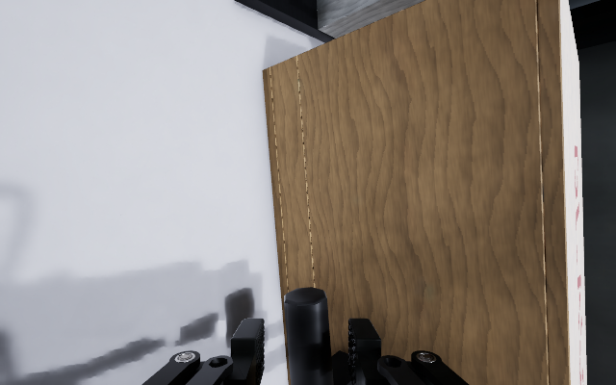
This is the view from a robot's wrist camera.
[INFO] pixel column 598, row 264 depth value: 49 centimeters
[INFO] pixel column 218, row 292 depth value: 14 centimeters
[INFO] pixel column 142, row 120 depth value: 11 centimeters
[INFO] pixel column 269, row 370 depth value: 16 centimeters
